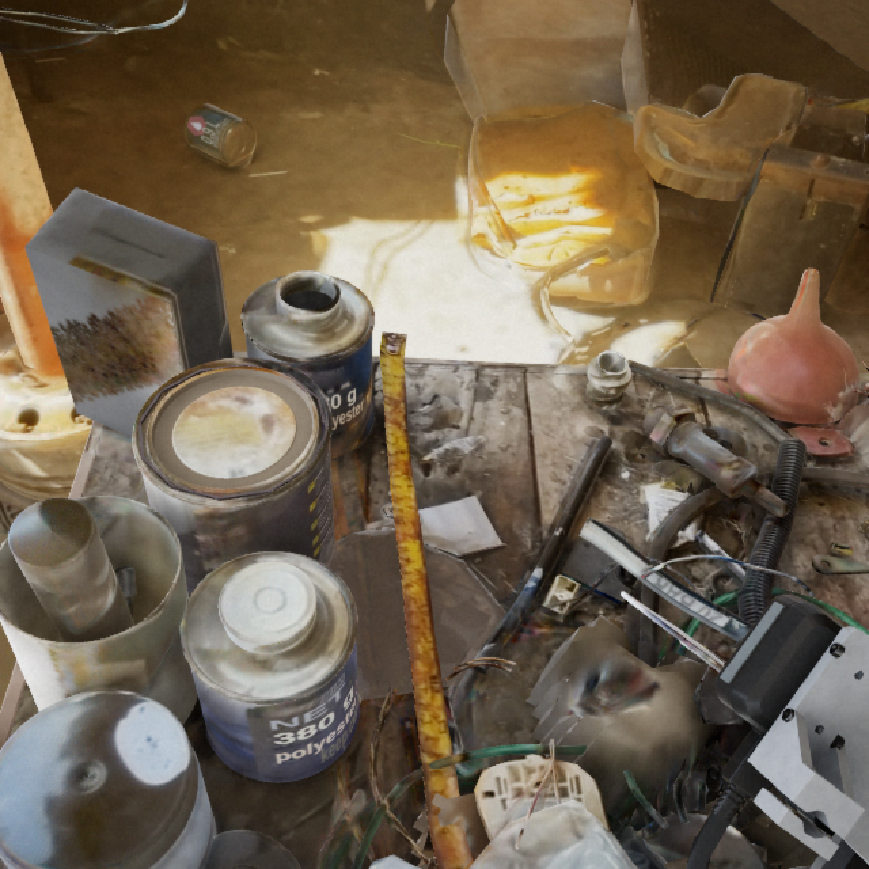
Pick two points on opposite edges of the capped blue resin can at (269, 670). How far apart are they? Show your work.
Physical size ≈ 12.0 cm
Edges: (268, 551), (271, 781)
Size in the image = √((271 - 268)² + (781 - 551)²) = 230 px
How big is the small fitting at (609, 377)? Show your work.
Physical size ≈ 4.4 cm
Edges: (607, 410), (611, 350)
Size in the image = √((611 - 607)² + (410 - 350)²) = 60 px
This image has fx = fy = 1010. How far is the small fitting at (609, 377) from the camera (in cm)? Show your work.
Depth = focal length × physical size / size in the image = 1010 × 4.4 / 60 = 74.1 cm
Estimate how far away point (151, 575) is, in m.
0.543
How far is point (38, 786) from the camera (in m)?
0.431
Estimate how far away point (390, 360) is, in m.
0.747
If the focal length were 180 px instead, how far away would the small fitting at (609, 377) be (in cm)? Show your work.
Depth = focal length × physical size / size in the image = 180 × 4.4 / 60 = 13.2 cm
